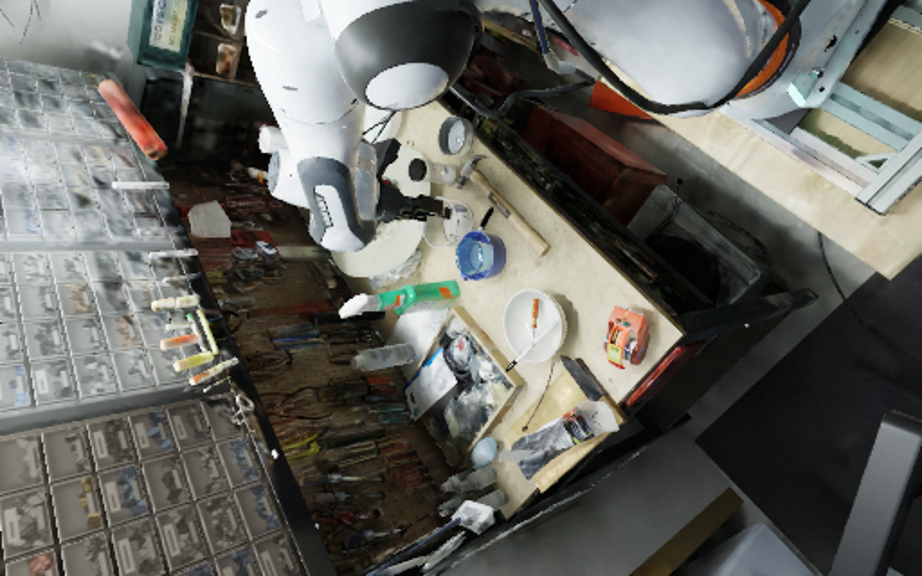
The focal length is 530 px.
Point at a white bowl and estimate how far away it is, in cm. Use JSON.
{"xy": [517, 310], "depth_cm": 106.8}
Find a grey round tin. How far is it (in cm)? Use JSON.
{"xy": [458, 123], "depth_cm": 119.1}
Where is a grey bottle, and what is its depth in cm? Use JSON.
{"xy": [366, 359], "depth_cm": 125.4}
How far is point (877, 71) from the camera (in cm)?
74.4
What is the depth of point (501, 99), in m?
1.710
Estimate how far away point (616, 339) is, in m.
0.872
